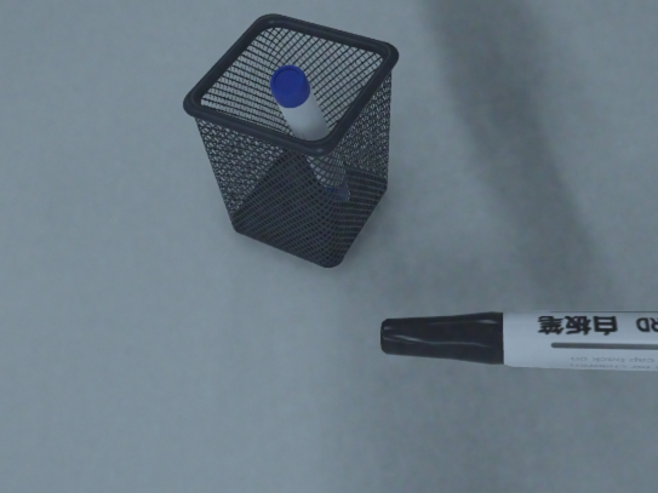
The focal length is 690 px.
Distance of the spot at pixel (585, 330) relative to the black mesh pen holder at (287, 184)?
The distance of the black mesh pen holder at (287, 184) from the spot at pixel (585, 330) is about 177 mm.
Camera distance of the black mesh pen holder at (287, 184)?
By my estimate, the black mesh pen holder at (287, 184) is 322 mm from the camera.
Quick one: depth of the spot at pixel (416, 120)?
The image puts the spot at pixel (416, 120) at a depth of 431 mm.
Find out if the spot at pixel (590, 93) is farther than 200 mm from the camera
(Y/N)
Y
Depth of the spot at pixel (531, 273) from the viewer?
Relative to the camera, the spot at pixel (531, 273) sits at a depth of 358 mm.
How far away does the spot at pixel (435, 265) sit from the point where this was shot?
Measured from the camera, the spot at pixel (435, 265) is 365 mm away.
